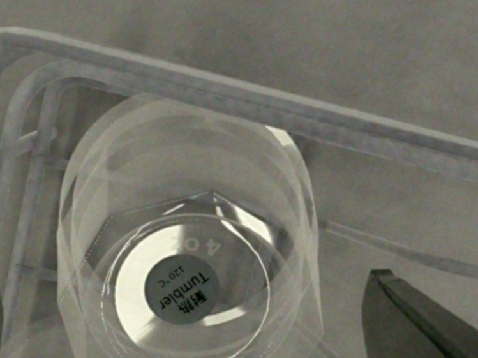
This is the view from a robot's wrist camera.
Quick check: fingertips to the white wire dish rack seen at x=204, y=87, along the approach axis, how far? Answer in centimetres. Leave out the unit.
1.0

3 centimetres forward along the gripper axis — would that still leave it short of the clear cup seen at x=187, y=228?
no

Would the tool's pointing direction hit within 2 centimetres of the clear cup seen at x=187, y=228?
yes

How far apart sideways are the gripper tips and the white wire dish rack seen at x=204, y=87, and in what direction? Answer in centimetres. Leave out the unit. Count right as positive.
+0.6

